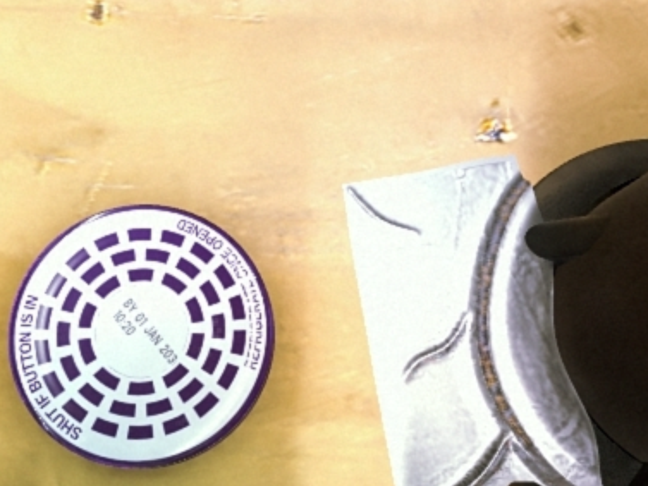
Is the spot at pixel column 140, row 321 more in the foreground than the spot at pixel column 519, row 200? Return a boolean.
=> True
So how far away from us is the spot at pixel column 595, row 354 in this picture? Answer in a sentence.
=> The spot at pixel column 595, row 354 sits about 0.143 meters away.
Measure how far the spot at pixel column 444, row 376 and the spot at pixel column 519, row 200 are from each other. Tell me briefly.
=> Looks like 0.051 meters.
